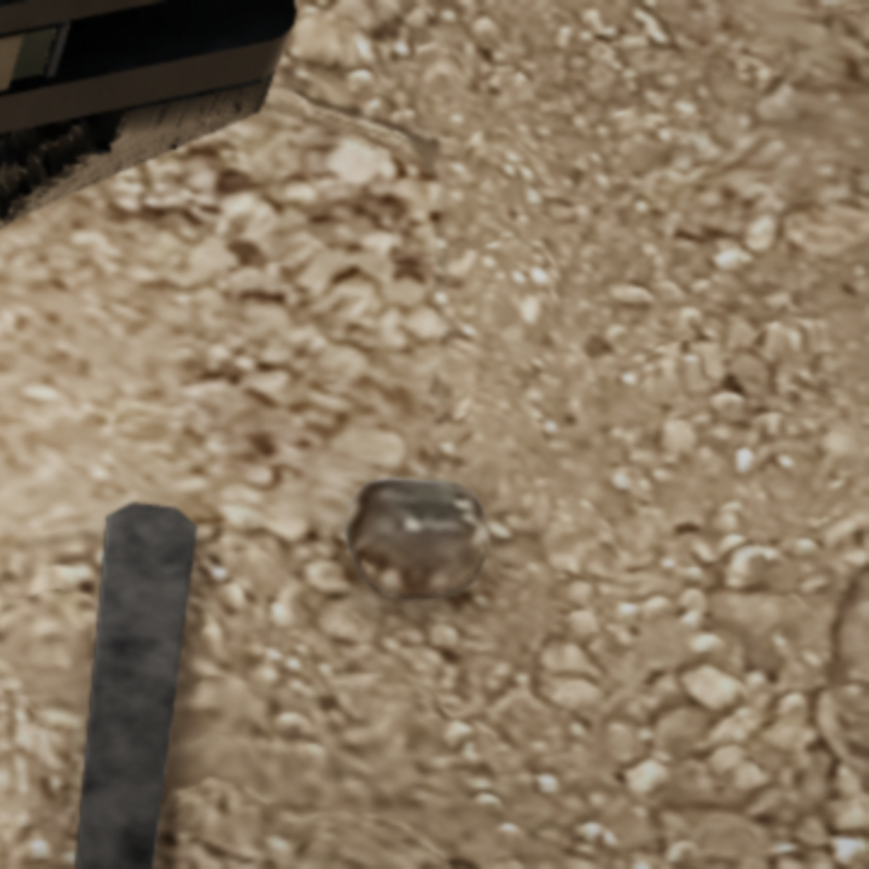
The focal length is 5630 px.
Check whether the width of the pebble is under 4 cm.
A) No B) Yes
Answer: B)
Need depth of the pebble from the camera.
A) 147 cm B) 296 cm C) 73 cm
Answer: C)
